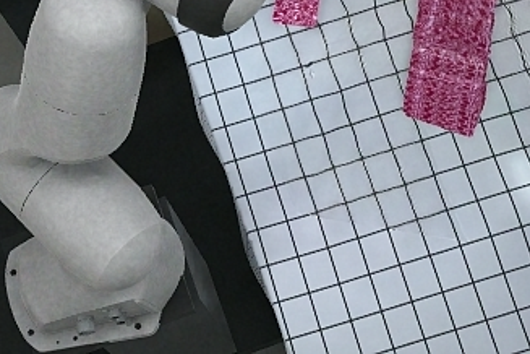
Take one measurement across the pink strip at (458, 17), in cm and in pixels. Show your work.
Real size ≈ 9.8 cm
Endpoints: (418, 10), (494, 24)
Size in pixels = √((494 − 418)² + (24 − 10)²) = 77 px
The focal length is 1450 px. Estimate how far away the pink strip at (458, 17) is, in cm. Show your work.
Distance = focal length × real size / size in pixels = 1450 × 9.8 / 77 = 184.5 cm
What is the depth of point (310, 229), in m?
1.790
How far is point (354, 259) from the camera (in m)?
1.770
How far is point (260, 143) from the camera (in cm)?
183.7
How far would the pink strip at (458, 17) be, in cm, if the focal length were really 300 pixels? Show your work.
Distance = focal length × real size / size in pixels = 300 × 9.8 / 77 = 38.2 cm
